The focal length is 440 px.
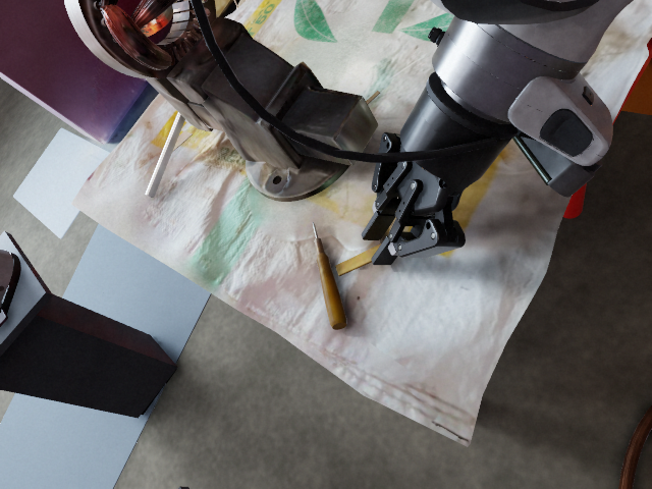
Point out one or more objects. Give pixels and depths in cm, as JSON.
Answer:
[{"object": "yellow handled screwdriver", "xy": [331, 303], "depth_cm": 42.8}]

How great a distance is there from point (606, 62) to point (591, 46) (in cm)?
23.0

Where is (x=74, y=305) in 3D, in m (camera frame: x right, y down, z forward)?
(-0.487, 0.117, 0.855)

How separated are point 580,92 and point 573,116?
26 mm

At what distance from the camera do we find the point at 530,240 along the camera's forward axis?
38.5 centimetres

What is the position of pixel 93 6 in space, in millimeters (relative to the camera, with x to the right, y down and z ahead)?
(-223, -228, 423)

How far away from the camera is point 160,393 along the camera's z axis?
3.109 feet

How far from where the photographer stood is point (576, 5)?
204 mm

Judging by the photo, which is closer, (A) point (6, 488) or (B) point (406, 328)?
(B) point (406, 328)

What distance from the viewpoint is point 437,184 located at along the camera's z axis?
13.56 inches

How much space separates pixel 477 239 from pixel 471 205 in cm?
4.0

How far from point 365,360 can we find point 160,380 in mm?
677

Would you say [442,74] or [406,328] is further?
[406,328]

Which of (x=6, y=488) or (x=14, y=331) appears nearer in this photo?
(x=14, y=331)

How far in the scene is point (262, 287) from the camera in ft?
1.617

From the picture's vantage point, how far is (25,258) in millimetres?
714

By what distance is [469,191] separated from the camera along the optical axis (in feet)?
1.456

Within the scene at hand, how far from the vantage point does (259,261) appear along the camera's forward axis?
1.684ft
